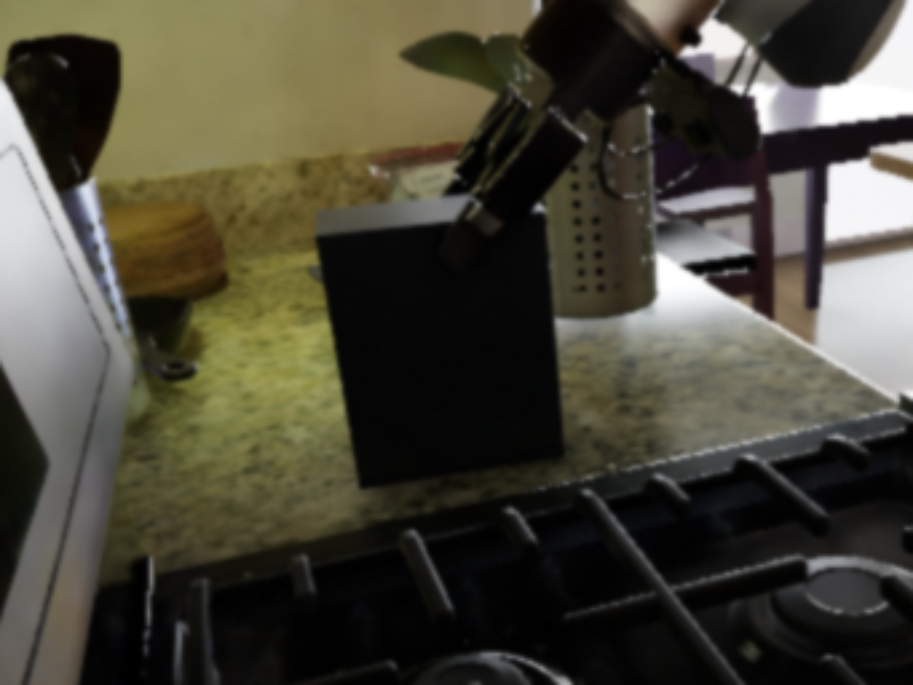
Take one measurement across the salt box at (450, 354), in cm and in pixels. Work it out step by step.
True size ≈ 17.3 cm
Edges: (425, 198), (470, 470)
Apparent size = √((470 − 425)² + (470 − 198)²) = 276 px
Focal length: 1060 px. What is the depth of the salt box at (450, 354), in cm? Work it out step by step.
Distance = focal length × true size / apparent size = 1060 × 17.3 / 276 = 66.4 cm
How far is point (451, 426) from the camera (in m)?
0.671
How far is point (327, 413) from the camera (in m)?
0.796
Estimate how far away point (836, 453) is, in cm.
63.9
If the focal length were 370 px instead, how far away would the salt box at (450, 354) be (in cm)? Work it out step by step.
Distance = focal length × true size / apparent size = 370 × 17.3 / 276 = 23.2 cm
